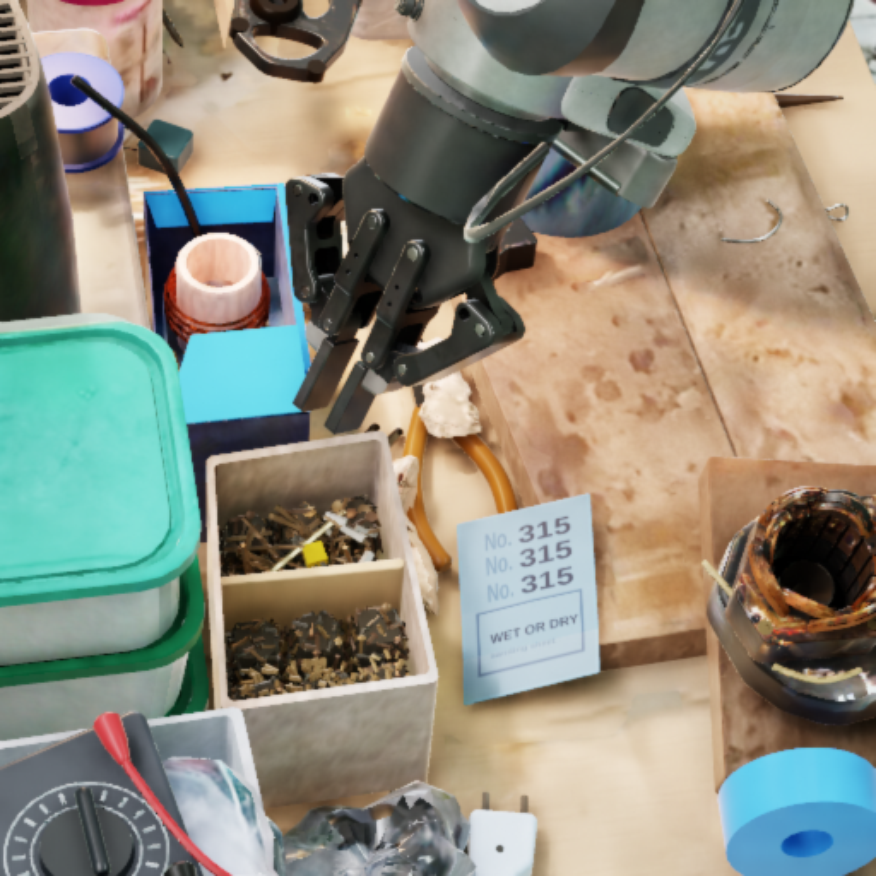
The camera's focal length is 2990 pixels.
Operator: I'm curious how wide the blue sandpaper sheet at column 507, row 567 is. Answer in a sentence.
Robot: A gripper closing on the blue sandpaper sheet at column 507, row 567 needs an opening of about 0.07 m.
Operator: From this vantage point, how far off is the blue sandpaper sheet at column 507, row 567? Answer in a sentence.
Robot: The estimated depth of the blue sandpaper sheet at column 507, row 567 from the camera is 1.46 m.
